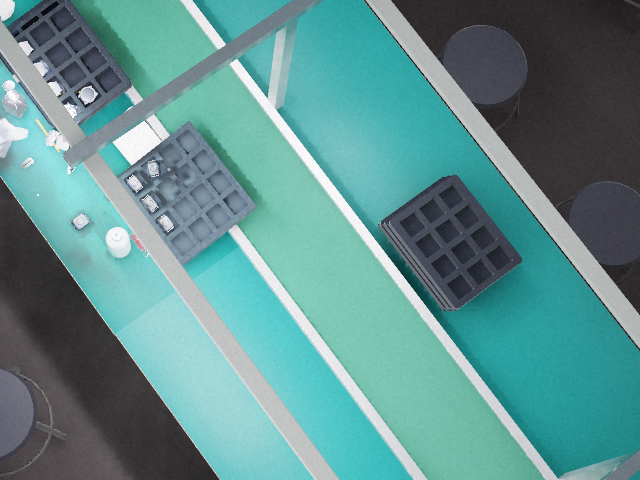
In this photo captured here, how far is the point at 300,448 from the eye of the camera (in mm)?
3654

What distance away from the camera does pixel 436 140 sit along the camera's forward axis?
4663 millimetres

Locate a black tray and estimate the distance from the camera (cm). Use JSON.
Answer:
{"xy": [189, 184], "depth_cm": 451.1}

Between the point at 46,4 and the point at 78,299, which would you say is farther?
the point at 78,299

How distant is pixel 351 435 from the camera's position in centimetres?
441.2

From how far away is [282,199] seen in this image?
4.55 metres

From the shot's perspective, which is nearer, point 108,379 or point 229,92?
point 229,92

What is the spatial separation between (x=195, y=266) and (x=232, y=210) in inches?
8.41

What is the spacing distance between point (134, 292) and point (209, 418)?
46.3 centimetres

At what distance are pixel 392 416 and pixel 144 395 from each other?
112.4 centimetres

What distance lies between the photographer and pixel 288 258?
14.792 ft

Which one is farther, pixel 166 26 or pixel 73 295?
pixel 73 295

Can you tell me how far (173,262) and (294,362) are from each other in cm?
83.9

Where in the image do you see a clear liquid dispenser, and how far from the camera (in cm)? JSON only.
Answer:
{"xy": [21, 104], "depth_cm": 449.4}

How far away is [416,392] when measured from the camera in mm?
4440

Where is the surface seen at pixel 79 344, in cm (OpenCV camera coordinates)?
(-87.6, 38.1, 516.1)

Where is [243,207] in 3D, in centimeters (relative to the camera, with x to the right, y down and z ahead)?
(-24.2, -10.3, 448.8)

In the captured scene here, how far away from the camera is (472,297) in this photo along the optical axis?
14.532ft

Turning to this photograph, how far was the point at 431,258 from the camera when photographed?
4.45 m

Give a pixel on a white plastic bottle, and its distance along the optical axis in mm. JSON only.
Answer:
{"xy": [117, 247], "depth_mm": 4365}
